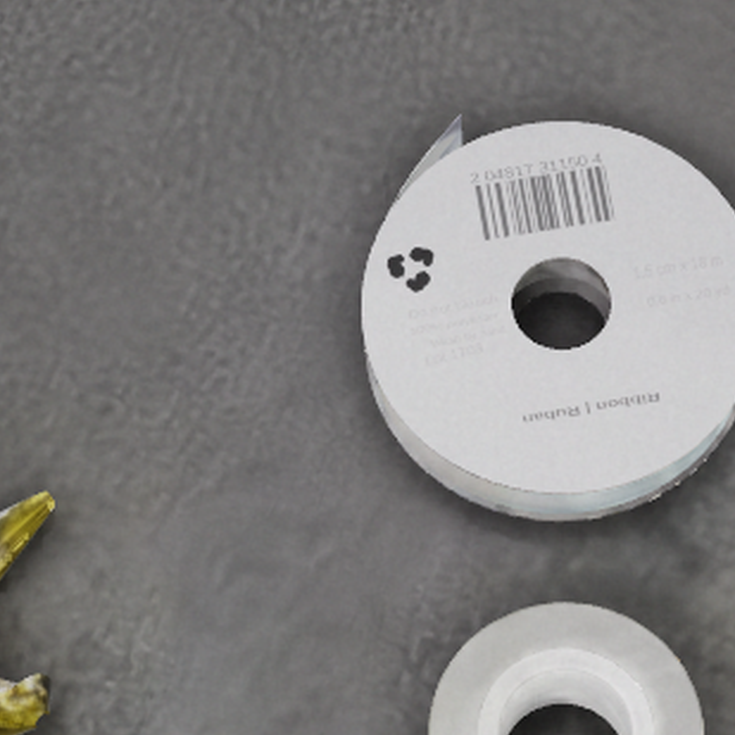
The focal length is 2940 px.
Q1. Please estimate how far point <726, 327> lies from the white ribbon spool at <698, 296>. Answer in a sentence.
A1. The direct distance between point <726, 327> and the white ribbon spool at <698, 296> works out to 0.009 m.

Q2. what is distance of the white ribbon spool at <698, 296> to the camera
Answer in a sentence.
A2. The camera is separated from the white ribbon spool at <698, 296> by 0.608 m.

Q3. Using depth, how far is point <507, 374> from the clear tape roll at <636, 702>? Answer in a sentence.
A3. Going straight from point <507, 374> to the clear tape roll at <636, 702> covers 0.076 m.

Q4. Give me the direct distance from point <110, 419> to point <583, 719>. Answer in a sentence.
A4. In the real scene, point <110, 419> and point <583, 719> are separated by 0.119 m, point to point.

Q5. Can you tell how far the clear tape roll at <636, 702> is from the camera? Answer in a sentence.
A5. The z-distance from the camera to the clear tape roll at <636, 702> is 0.569 m.

